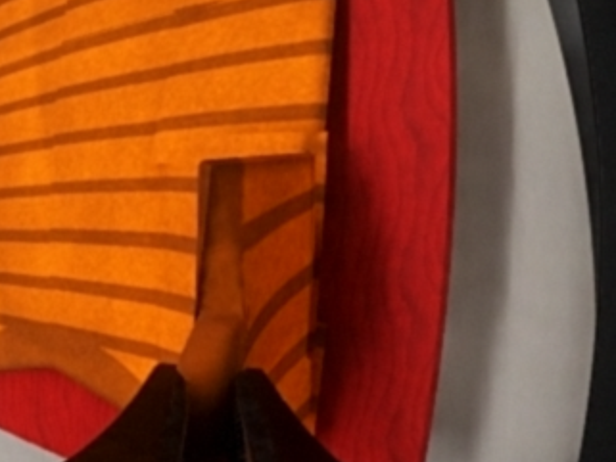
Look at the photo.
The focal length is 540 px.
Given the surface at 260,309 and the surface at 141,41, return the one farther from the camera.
the surface at 141,41
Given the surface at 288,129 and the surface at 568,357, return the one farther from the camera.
the surface at 568,357
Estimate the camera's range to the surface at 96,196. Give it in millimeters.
roughly 251 mm
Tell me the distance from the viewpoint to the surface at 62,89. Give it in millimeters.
roughly 262 mm
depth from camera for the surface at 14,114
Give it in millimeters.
roughly 279 mm
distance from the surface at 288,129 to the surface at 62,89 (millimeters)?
roughly 146 mm
